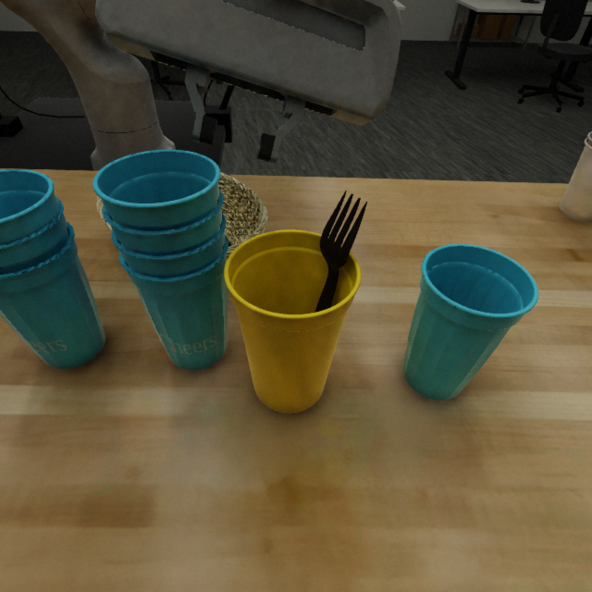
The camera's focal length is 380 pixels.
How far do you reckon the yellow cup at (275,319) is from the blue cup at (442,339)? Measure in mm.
127 millimetres

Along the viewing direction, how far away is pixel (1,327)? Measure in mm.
365 millimetres

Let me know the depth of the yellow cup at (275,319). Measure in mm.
217 millimetres

